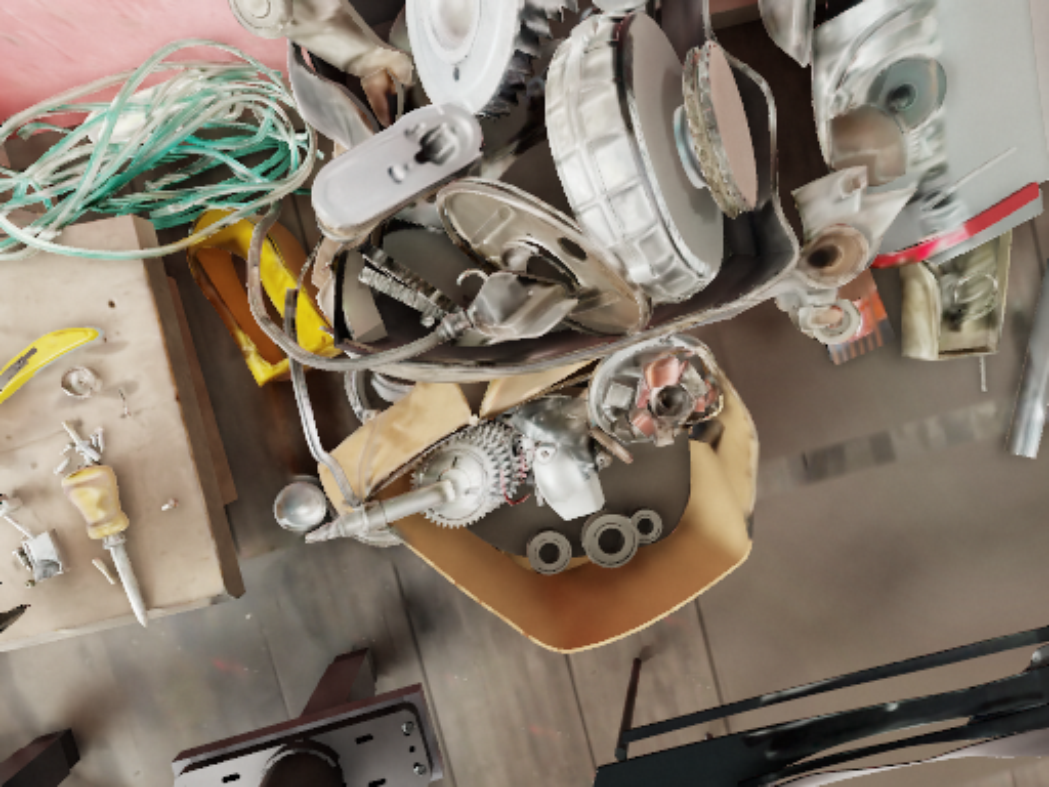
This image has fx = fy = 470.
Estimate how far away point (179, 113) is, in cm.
42.6
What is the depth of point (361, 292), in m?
0.360
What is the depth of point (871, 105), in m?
0.406
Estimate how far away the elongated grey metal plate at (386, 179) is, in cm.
30.8
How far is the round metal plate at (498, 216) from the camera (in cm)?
30.2
